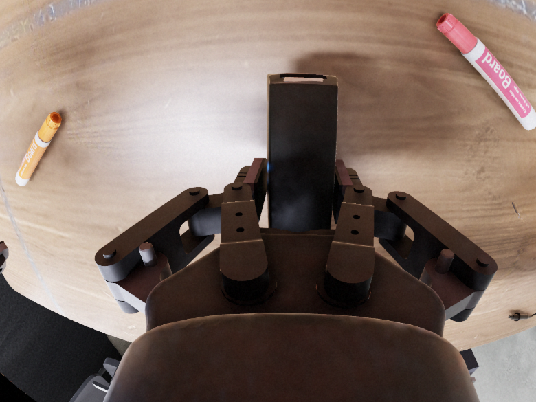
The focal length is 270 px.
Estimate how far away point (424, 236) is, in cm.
8.9
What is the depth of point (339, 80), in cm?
17.3
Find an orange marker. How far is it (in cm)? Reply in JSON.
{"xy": [35, 157], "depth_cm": 18.4}
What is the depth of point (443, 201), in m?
0.207
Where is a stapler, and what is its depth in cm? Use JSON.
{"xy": [314, 99], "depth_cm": 11.0}
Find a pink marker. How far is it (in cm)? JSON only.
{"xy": [499, 81], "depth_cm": 14.9}
